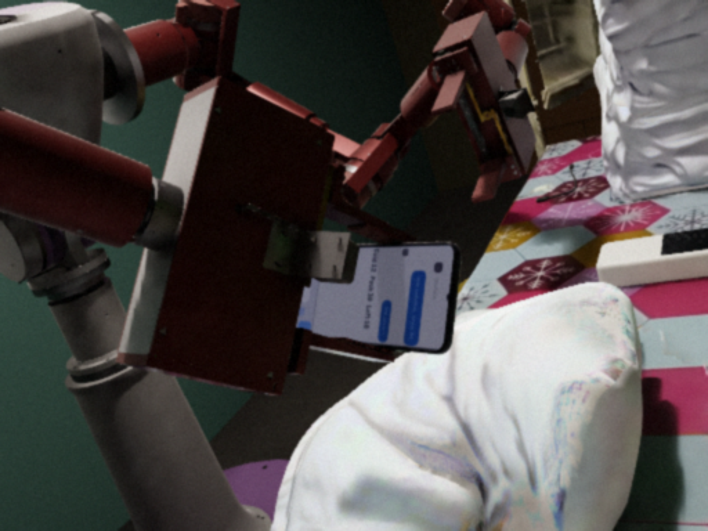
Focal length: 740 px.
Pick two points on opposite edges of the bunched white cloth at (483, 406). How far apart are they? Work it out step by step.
Actual span ≈ 23.6 cm
Edges: (351, 406), (643, 406)
Apparent span = 643 - 351 = 292 px
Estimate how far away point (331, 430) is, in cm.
62.5
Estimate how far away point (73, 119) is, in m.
1.039
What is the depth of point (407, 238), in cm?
50.0
